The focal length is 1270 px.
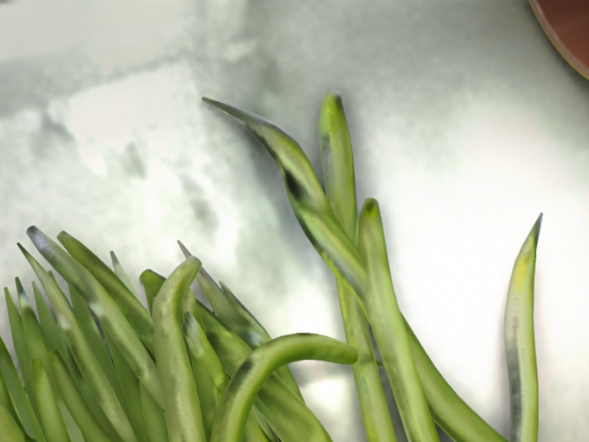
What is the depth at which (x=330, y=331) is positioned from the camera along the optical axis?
16.50 inches

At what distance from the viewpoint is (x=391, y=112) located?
442mm

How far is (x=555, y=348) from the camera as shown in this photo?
1.394 feet

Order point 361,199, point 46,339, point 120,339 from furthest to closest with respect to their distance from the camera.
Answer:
point 361,199, point 46,339, point 120,339

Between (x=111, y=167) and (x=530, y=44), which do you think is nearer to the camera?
(x=111, y=167)

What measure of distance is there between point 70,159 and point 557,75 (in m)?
0.174

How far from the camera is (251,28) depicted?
1.461ft

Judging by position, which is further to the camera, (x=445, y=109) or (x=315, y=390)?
(x=445, y=109)

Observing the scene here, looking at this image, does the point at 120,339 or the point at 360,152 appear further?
the point at 360,152

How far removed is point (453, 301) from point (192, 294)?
0.297ft

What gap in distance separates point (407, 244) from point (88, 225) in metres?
0.107

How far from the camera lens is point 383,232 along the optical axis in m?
0.416

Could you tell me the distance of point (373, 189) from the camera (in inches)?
17.08

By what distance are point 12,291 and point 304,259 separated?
3.80 inches

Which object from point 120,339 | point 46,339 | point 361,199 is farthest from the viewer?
point 361,199

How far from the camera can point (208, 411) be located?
37.8 cm

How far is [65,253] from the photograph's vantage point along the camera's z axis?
38.5 centimetres

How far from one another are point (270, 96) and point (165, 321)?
0.325 feet

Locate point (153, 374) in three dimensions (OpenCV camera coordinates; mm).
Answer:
(-42, 45, 374)

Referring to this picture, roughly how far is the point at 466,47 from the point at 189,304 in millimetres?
141

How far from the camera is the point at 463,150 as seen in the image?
441 millimetres

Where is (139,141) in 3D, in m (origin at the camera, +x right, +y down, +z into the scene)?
(-0.053, -0.027, 0.430)

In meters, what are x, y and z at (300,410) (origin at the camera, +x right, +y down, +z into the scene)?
(0.002, 0.057, 0.381)
